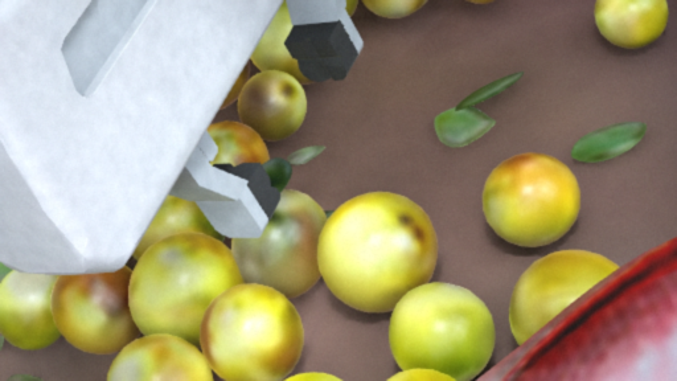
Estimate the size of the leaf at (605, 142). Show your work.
True size ≈ 2.8 cm
Edges: (571, 154), (646, 129)
Size in pixels = √((646 - 571)² + (154 - 129)²) = 79 px
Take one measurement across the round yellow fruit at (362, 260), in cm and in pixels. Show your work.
True size ≈ 4.1 cm
Edges: (329, 288), (424, 211)
Size in pixels = √((424 - 329)² + (288 - 211)²) = 122 px
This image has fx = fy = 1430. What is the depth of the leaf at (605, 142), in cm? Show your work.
Distance = focal length × true size / size in pixels = 1430 × 2.8 / 79 = 50.7 cm
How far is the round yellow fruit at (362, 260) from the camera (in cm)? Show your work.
Distance = focal length × true size / size in pixels = 1430 × 4.1 / 122 = 48.1 cm
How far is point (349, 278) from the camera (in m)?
0.472
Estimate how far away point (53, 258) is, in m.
0.357
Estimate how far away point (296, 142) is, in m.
0.584
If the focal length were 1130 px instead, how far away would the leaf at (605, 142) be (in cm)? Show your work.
Distance = focal length × true size / size in pixels = 1130 × 2.8 / 79 = 40.1 cm
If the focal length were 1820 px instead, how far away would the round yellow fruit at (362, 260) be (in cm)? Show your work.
Distance = focal length × true size / size in pixels = 1820 × 4.1 / 122 = 61.2 cm
